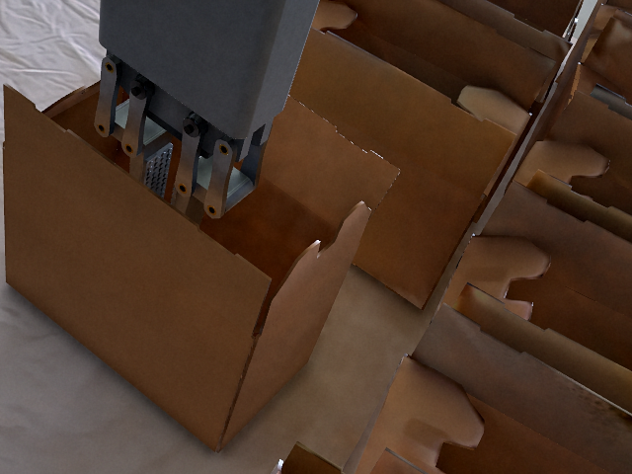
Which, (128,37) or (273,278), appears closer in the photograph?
(128,37)

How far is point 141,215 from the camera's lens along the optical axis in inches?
18.78

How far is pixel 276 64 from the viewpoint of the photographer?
1.300ft

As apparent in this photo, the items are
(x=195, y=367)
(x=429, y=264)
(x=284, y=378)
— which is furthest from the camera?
(x=429, y=264)

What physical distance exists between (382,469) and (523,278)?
17.2 centimetres

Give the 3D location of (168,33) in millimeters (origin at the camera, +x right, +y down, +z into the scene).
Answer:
(-67, -92, 405)

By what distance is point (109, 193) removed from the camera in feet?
1.585

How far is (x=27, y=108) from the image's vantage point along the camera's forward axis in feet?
1.589

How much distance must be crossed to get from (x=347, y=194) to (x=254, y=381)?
12.5 cm

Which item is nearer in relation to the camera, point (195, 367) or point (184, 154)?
point (184, 154)

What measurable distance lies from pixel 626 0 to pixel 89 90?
0.485 meters

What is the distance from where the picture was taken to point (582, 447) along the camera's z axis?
1.563ft

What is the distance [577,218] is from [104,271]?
0.285 metres

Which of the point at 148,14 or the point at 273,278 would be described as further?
the point at 273,278

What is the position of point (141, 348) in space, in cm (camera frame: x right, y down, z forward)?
(-10.8, 6.9, 55.7)

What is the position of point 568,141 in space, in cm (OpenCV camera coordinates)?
(17.5, -6.6, 62.8)

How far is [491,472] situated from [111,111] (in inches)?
11.71

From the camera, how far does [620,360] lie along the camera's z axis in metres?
0.580

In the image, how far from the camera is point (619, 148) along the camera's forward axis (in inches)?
24.13

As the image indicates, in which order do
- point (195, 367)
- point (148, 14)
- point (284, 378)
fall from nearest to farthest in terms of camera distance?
point (148, 14), point (195, 367), point (284, 378)

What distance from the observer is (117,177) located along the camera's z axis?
0.471 metres

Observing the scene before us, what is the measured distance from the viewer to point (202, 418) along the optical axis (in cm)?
56.1

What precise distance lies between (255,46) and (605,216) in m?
0.262
